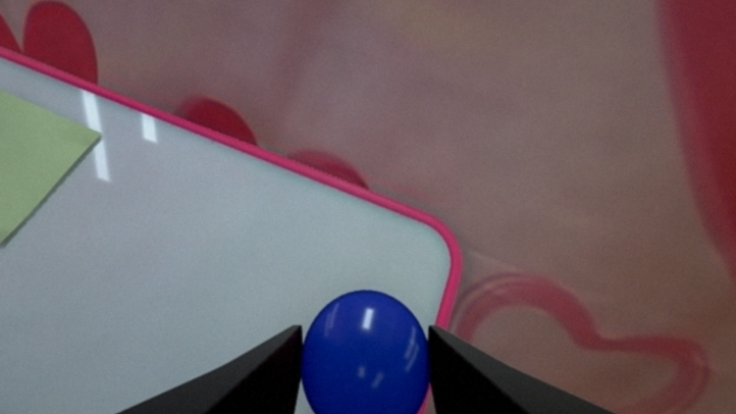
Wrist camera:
Q1. wrist cam: the yellow-green sticky note @ (x=22, y=154) above or below the jaws' center line, how far
(Unit: cm)
A1. 5.7cm up

Q2. How big is the sideways gap from the hand to the yellow-green sticky note @ (x=22, y=154), and which way? (Unit: cm)
A2. 20.6cm left

Q3. Given the gripper's current pointing direction, how far ahead of the fingertips is the yellow-green sticky note @ (x=22, y=154)? (Unit: cm)
A3. roughly 9.0cm

